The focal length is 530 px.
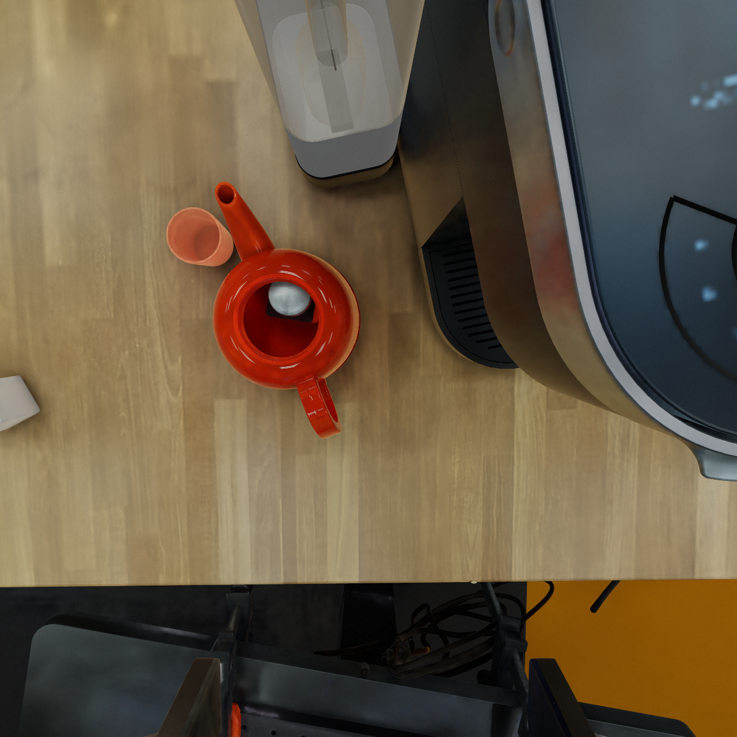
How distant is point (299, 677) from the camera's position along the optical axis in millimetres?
462

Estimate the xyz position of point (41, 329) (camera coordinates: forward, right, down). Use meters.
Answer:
(0.443, -0.272, -0.032)

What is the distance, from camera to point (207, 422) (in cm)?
45.1

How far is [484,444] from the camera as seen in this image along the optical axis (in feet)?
1.497

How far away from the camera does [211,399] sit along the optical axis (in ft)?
1.476

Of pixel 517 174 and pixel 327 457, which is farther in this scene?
pixel 327 457

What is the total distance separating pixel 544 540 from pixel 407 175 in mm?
328

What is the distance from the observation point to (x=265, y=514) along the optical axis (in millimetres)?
459

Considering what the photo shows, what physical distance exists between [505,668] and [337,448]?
28.2 cm

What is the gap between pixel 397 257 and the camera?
0.441 metres

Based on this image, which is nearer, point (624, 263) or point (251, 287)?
point (624, 263)

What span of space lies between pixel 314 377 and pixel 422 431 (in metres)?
0.130

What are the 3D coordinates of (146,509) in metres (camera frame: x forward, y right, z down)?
(0.457, -0.191, 0.122)

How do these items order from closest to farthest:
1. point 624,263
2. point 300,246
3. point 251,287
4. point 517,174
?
point 624,263, point 517,174, point 251,287, point 300,246

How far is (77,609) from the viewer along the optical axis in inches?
48.42

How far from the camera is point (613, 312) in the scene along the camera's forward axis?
14.0 cm

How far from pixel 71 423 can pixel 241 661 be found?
251mm
